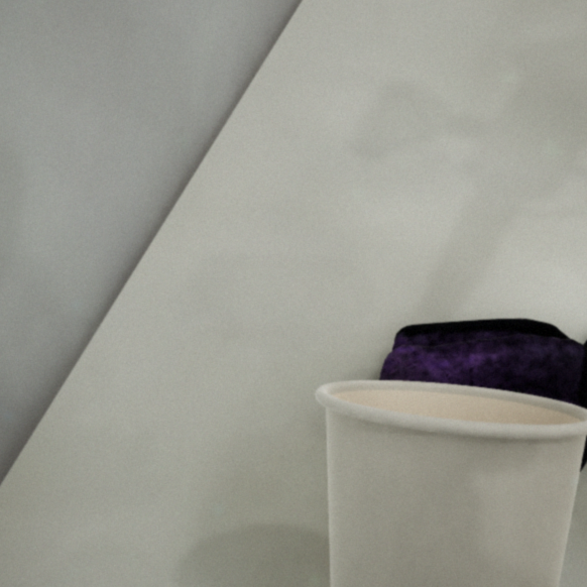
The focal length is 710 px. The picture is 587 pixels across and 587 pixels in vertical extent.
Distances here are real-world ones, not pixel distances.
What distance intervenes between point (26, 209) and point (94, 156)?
73 mm

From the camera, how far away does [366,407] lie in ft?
0.533

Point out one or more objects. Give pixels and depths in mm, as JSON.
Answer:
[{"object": "white cup", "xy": [493, 507], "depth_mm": 156}]

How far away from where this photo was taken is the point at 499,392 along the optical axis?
0.214 m

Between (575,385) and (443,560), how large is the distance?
0.822ft

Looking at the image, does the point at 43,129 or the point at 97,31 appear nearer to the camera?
the point at 43,129

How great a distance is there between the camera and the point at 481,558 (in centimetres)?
15.7

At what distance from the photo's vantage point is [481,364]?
15.03 inches

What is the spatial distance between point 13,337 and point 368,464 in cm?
30.9

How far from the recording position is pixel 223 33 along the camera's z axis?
62.3 cm

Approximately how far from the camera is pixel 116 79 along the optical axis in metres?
0.474

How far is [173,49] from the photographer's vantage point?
54.3cm

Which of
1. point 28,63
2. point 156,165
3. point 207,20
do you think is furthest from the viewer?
point 207,20

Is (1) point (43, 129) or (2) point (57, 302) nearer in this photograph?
(1) point (43, 129)

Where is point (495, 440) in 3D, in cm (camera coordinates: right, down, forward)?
(4.4, 3.2, 15.4)

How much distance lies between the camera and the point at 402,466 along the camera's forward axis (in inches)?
6.28

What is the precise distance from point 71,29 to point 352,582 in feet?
1.196

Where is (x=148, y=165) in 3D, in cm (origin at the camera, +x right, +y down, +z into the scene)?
(-10.8, -9.6, 53.5)
